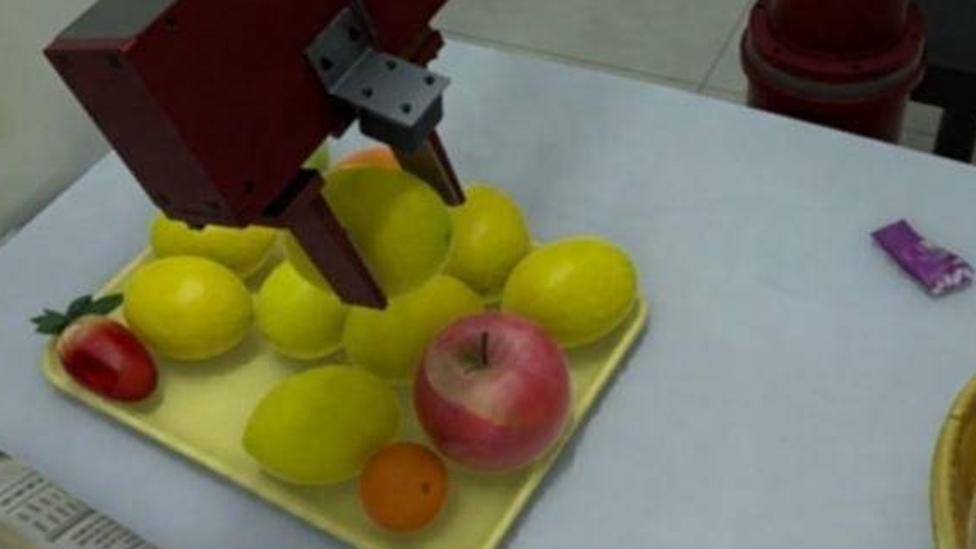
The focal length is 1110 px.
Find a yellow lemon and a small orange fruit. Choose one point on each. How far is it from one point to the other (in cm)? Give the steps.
Yellow lemon: at (186, 314), depth ≈ 61.4 cm
Small orange fruit: at (415, 488), depth ≈ 53.5 cm
Difference across the image ≈ 15.7 cm
Depth difference = 61.4 - 53.5 = 7.9 cm
Total distance = √(difference across the image² + depth difference²) = √(15.7² + 7.9²) = 17.6 cm
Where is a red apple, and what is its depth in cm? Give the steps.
Location: (503, 409)
Edges: (467, 315), (517, 468)
Apparent size = √((517 - 467)² + (468 - 315)²) = 161 px
Real size ≈ 8.1 cm
Distance = focal length · real size / apparent size = 1110 · 8.1 / 161 = 55.8 cm
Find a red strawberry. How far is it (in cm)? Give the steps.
Location: (102, 345)
Edges: (61, 370), (135, 336)
Apparent size = √((135 - 61)² + (370 - 336)²) = 81 px
Real size ≈ 4.3 cm
Distance = focal length · real size / apparent size = 1110 · 4.3 / 81 = 58.9 cm
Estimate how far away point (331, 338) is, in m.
0.620
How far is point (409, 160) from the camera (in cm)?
47.3
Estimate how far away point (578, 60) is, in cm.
205.9
